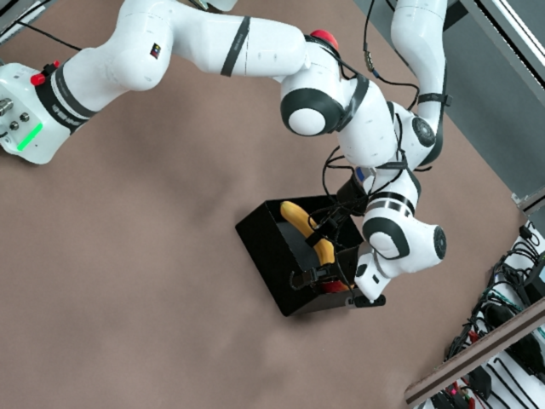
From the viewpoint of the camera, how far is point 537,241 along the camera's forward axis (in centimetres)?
544.3

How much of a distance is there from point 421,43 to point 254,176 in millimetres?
496

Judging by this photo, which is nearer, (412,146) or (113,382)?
(113,382)

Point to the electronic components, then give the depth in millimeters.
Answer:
(484, 382), 4685 millimeters

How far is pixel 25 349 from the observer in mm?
3517

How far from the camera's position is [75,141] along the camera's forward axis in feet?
13.149

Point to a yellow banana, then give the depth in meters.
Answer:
(301, 218), 4.282 meters

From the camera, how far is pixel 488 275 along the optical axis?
16.666 ft

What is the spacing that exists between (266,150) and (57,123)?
0.900 meters

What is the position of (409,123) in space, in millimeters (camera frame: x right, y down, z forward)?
(285, -168, 4144)

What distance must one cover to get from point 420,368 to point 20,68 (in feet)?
4.161

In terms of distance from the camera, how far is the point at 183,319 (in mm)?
3941

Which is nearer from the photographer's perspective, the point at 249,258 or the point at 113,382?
the point at 113,382

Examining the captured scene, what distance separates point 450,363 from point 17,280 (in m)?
1.136

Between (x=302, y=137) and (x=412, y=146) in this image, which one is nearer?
(x=412, y=146)

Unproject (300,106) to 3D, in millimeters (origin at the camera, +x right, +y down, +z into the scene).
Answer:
(51, -179, 3662)

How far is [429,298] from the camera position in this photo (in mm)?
4769

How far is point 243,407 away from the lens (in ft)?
12.873

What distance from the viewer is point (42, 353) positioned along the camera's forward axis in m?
3.548
